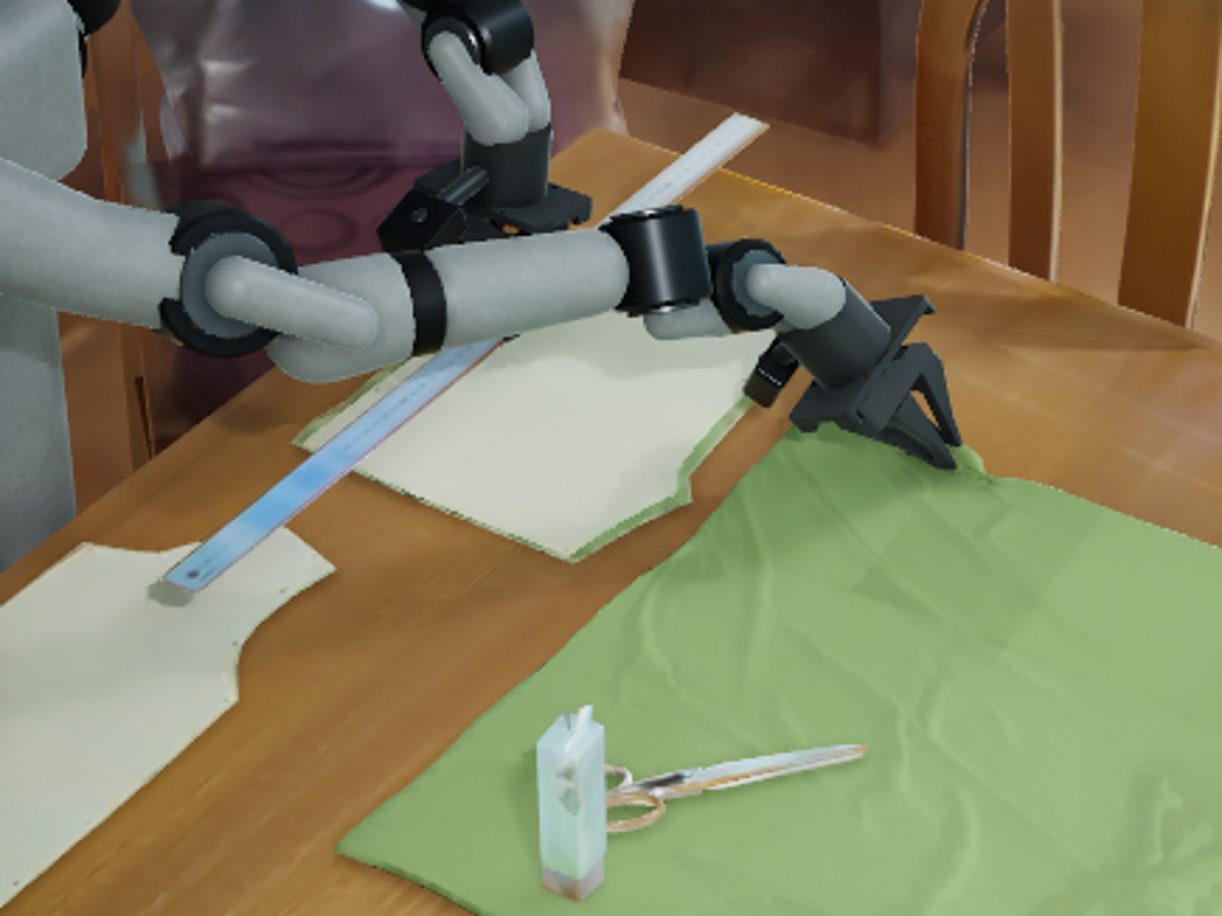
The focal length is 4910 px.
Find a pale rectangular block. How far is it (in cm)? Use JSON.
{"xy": [582, 785], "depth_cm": 278.9}
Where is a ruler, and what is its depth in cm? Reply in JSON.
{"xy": [217, 546], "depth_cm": 303.4}
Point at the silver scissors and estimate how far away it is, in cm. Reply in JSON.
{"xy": [759, 771], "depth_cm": 292.6}
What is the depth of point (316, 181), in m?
4.054
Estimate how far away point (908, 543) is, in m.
3.108
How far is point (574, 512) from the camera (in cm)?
315.7
